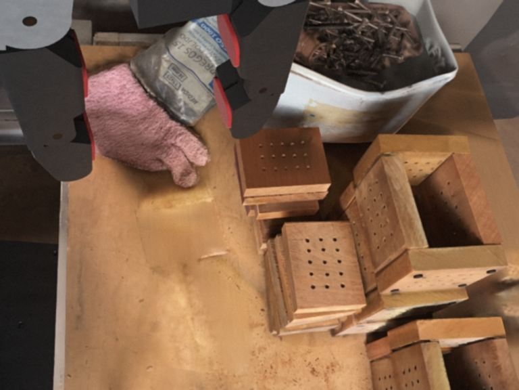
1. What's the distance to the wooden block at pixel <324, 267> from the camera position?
Approx. 0.503 m
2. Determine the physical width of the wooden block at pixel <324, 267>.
Approx. 0.071 m
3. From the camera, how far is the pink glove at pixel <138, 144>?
Approx. 0.627 m
